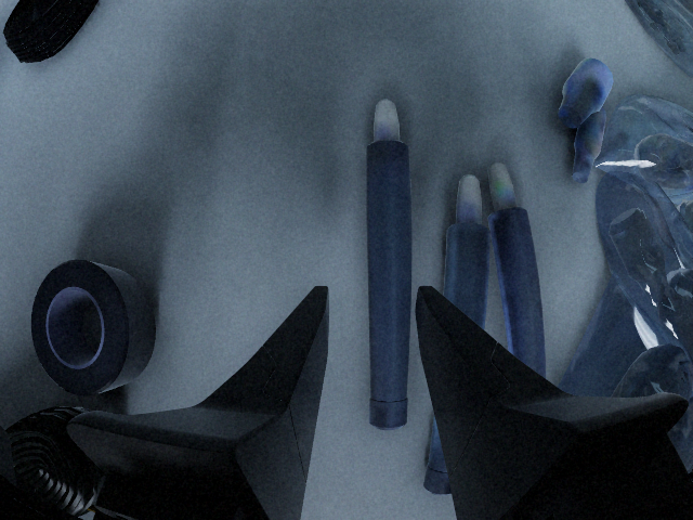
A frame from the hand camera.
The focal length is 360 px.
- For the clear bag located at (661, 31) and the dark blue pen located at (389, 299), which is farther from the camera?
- the clear bag
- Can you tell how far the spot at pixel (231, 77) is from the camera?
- 14.0 cm
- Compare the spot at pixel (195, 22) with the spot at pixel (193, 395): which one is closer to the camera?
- the spot at pixel (193, 395)
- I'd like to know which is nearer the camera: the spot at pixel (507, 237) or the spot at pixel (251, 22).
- the spot at pixel (507, 237)
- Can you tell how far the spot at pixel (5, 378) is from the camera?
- 11.0 cm
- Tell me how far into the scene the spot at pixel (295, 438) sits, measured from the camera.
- 6.5 cm
